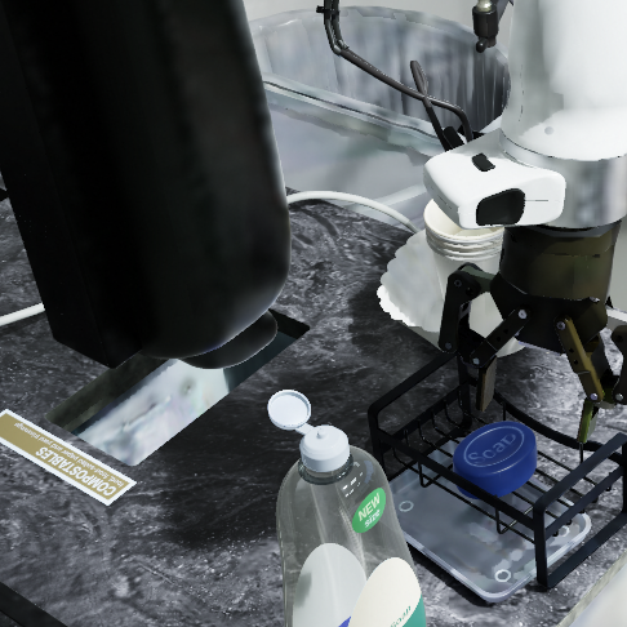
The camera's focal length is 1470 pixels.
Q: ok so the spot at (139, 616) and the spot at (320, 34), which one is further away from the camera in this shot
A: spot at (320, 34)
Q: in the picture how much farther away the spot at (351, 119) is than the black wire rack at (536, 534)
Give it in millimeters. Leave out the unit.
A: 889
Q: How distant is the black wire rack at (536, 534) from the spot at (232, 111) in millimeters? Leave out the unit.
A: 527
